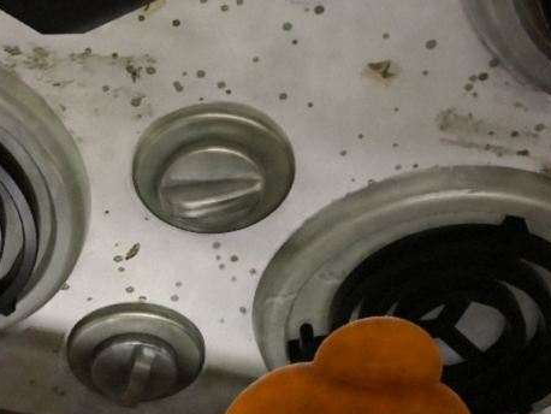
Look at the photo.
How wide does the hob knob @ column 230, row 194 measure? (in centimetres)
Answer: ~3.4 cm
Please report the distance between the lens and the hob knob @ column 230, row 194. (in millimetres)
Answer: ~351 mm
